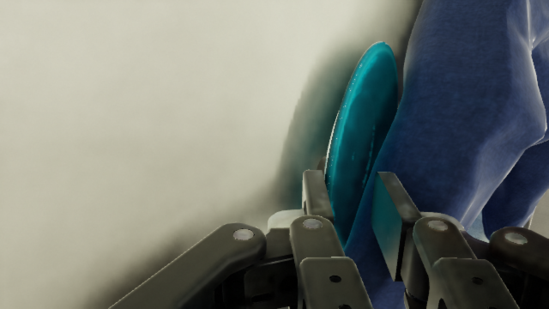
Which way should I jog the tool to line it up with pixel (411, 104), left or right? right
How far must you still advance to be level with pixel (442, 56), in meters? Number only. 0.048
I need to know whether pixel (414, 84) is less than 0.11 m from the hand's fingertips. Yes
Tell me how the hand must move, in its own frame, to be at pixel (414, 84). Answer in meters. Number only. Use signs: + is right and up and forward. (+0.035, +0.030, +0.047)
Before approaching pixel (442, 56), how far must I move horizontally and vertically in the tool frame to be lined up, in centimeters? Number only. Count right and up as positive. (+4.5, +4.2)
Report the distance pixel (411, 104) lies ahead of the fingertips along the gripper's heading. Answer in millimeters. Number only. 39
